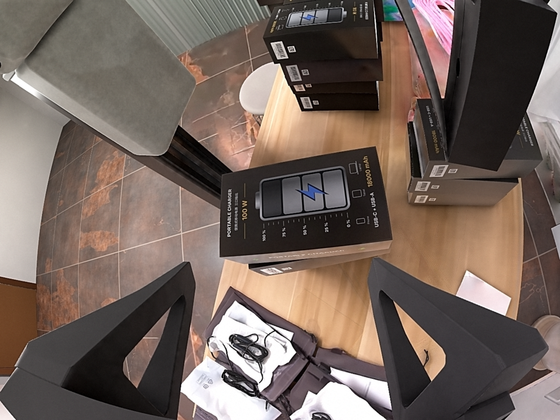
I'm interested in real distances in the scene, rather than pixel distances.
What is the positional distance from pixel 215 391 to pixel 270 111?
642mm

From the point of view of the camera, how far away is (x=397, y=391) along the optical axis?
3.02 inches

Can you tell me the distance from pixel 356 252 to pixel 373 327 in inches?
8.66

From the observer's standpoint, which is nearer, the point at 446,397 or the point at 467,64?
the point at 446,397

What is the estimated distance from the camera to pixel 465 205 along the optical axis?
430mm

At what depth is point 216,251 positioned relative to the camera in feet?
4.616

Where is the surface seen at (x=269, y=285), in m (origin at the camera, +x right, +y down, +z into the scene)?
(-0.021, 0.147, 0.513)

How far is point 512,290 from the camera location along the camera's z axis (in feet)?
1.155

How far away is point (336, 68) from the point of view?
1.395 ft

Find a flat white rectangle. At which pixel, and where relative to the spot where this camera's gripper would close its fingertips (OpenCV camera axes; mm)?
(378, 397), offset (167, 292, 251)

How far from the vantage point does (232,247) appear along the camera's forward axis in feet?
0.940

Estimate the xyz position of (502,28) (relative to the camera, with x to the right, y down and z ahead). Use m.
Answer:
(0.149, -0.121, 0.108)

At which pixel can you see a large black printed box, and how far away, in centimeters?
(316, 40), 36.6 centimeters

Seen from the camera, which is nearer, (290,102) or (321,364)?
(321,364)

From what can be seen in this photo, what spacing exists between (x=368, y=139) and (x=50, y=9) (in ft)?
1.887

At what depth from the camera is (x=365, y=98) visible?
519 millimetres

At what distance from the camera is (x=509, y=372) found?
35 mm

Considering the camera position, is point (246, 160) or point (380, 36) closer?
point (380, 36)

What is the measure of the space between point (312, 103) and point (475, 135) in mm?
426
